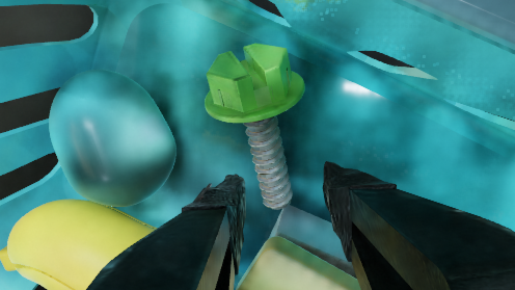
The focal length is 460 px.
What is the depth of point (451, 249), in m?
0.079
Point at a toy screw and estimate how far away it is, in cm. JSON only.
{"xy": [254, 98], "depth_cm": 13.8}
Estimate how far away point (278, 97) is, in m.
0.140
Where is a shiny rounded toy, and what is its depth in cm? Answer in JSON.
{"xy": [114, 137], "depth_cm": 14.7}
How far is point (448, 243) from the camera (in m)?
0.082
